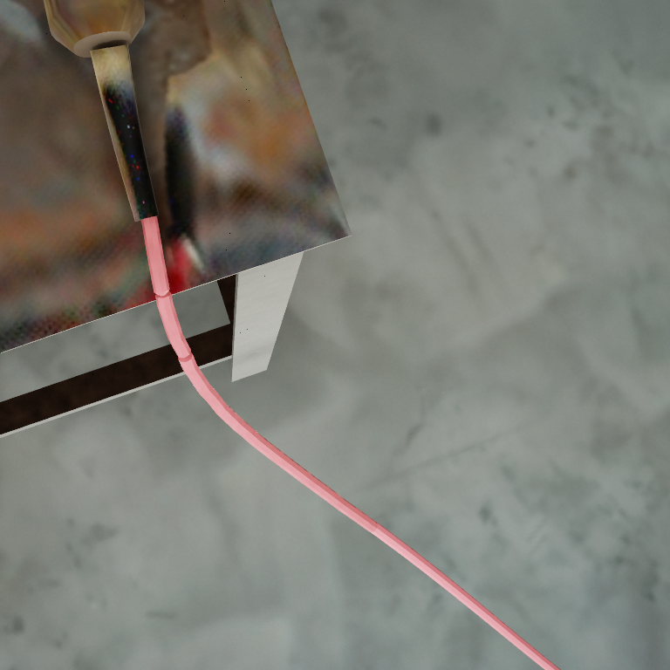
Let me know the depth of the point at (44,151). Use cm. 68.4 cm, roughly.
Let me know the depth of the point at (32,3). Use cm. 69.1 cm, roughly.
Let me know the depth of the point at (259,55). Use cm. 69.7 cm, roughly.
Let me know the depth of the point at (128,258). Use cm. 68.1 cm, roughly.
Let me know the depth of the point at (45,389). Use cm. 118.7 cm, roughly.
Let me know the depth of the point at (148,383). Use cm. 119.4 cm, roughly.
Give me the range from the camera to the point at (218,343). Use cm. It's about 120.1 cm away.
